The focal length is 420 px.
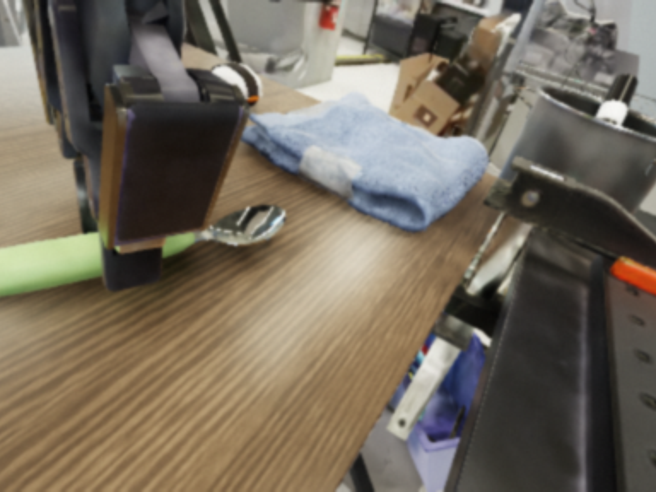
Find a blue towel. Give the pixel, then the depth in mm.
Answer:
(402, 195), 273 mm

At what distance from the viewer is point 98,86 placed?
128mm

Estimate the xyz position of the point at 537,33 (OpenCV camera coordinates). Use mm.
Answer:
(698, -708, 1393)

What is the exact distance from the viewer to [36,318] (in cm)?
17.2

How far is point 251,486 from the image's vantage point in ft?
0.453

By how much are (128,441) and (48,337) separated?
0.186 ft

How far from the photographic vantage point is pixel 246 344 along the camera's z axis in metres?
0.183

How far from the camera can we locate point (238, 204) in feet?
0.888

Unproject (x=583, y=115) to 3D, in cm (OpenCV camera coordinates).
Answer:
(14.6, -7.5, 23.8)

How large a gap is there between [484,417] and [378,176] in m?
0.178

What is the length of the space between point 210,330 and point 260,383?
0.034m

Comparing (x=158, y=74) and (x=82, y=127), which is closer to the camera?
(x=158, y=74)

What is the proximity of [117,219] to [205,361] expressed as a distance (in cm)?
7.3

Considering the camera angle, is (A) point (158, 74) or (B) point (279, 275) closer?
(A) point (158, 74)

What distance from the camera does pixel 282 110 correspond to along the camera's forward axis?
1.402 feet

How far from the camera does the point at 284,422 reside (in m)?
0.158

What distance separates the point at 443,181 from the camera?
303 mm

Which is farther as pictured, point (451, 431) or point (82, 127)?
point (451, 431)
